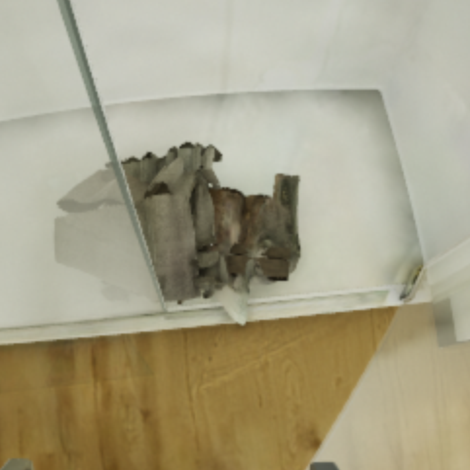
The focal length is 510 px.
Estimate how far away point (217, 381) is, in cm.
134.9
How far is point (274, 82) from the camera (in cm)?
149.6
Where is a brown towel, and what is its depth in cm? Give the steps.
Location: (264, 229)
Edge pixels: (247, 195), (247, 319)
Apparent size = 319 - 195 = 124 px
Real size ≈ 33.6 cm
Distance = focal length × real size / apparent size = 510 × 33.6 / 124 = 138.2 cm
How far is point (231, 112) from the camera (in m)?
1.502
